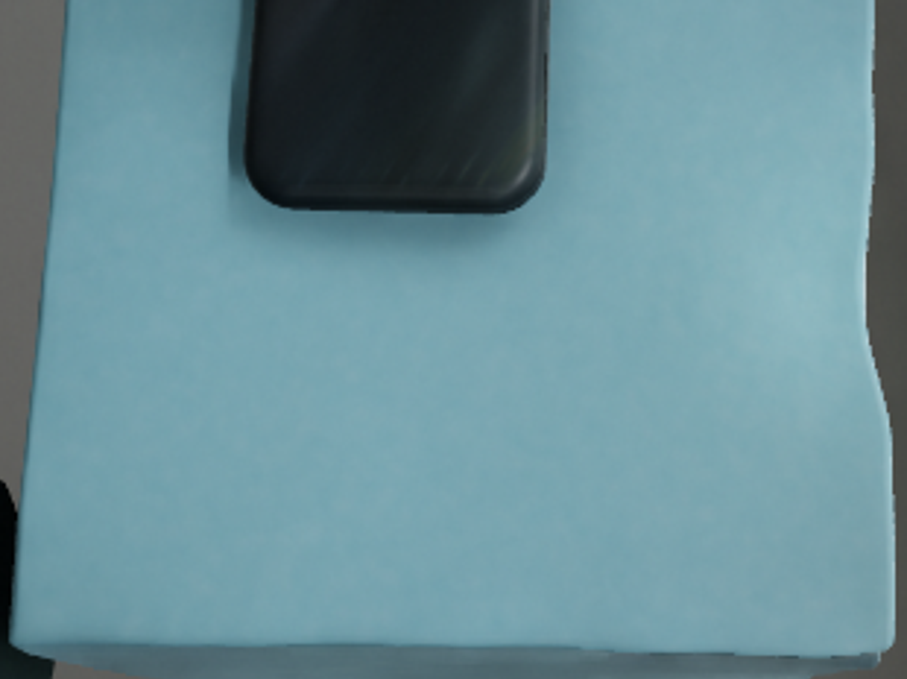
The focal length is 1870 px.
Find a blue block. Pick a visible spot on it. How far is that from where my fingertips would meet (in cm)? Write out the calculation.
Where the fingertips would meet: pixel (580, 429), depth ≈ 15.1 cm
Blue block: pixel (232, 343), depth ≈ 13.2 cm
Ahead = object depth − fingertip depth = 13.2 − 15.1 = -1.9 cm
Right of the fingertips ≈ -2.4 cm
Down from the fingertips ≈ -0.8 cm
Distance = √(ahead² + right² + down²) = √((-1.9)² + (-2.4)² + (-0.8)²) = 3.2 cm
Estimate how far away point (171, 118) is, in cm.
13.6
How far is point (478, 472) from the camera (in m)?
0.13
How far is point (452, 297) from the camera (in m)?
0.13
